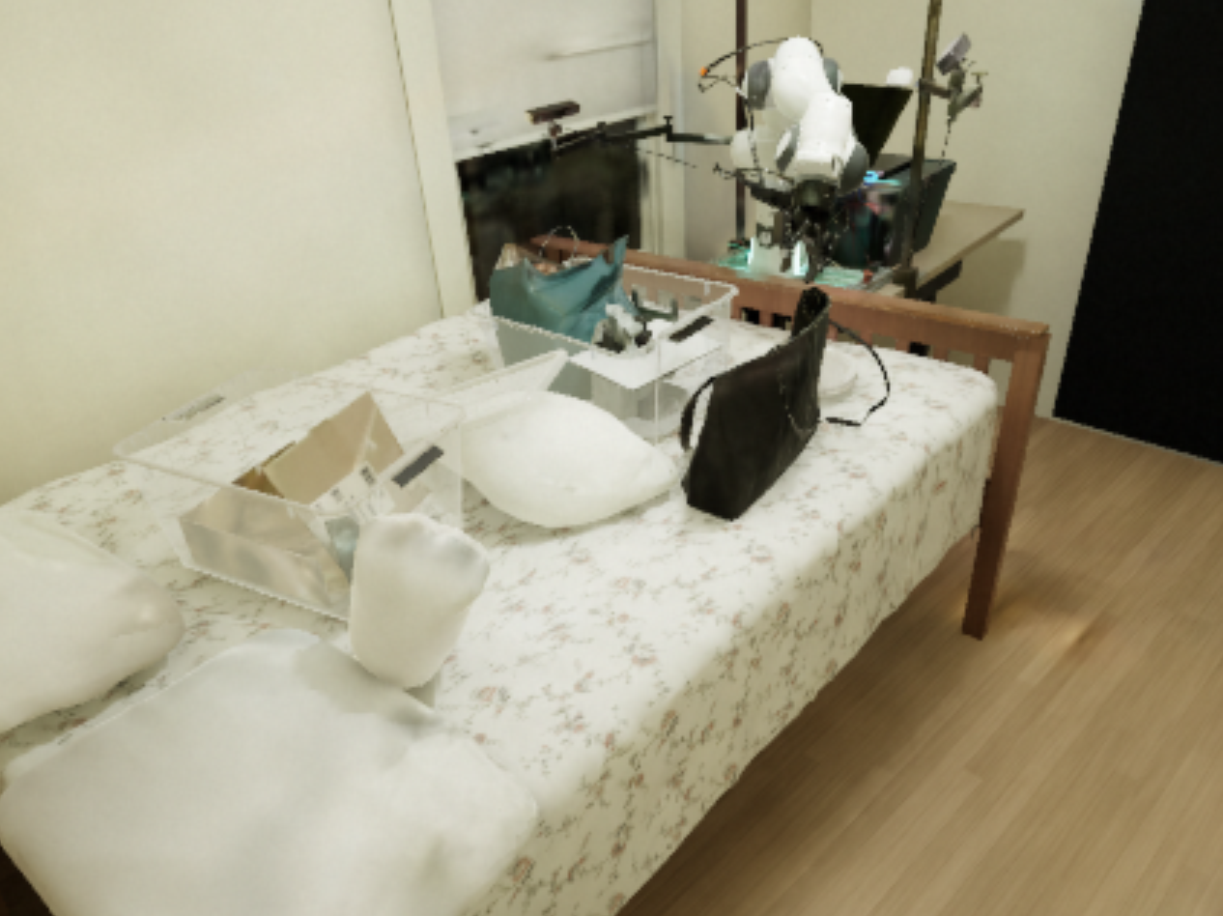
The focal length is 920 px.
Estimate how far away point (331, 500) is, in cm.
164.3
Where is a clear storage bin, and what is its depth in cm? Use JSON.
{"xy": [195, 517], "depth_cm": 163.4}
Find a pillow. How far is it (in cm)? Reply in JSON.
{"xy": [381, 839], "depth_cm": 113.2}
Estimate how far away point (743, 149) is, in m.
2.383
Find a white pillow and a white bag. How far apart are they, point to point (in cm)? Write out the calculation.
White pillow: pixel (595, 459), depth ~ 174.4 cm
White bag: pixel (430, 613), depth ~ 127.1 cm
Gap across the image ~ 33.8 cm
Depth gap = 174.4 - 127.1 = 47.3 cm
Distance = sqrt(gap across the image**2 + depth gap**2) = sqrt(33.8**2 + 47.3**2) = 58.1 cm
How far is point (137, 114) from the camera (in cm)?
211.2
